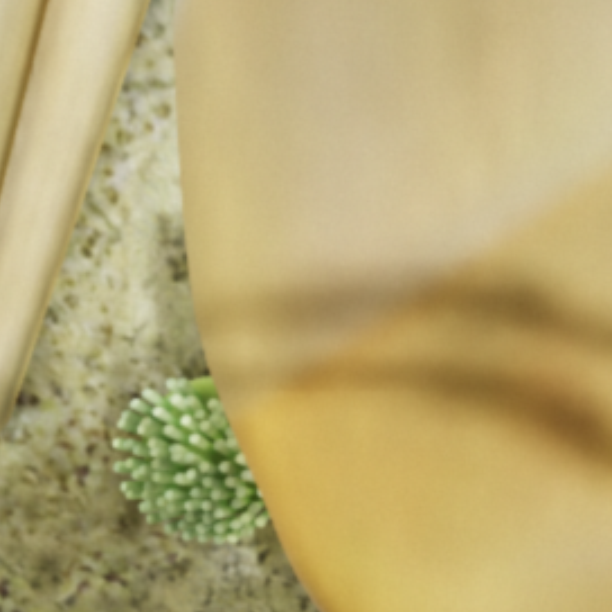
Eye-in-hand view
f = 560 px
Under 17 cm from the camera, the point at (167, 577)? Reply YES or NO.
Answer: NO
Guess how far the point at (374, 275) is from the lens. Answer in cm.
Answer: About 7.4 cm
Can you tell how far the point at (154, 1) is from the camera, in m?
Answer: About 0.226 m
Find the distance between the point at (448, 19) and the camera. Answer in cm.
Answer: About 6.5 cm
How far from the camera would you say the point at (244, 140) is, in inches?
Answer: About 2.9 in
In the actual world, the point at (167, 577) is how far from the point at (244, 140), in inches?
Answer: About 9.6 in
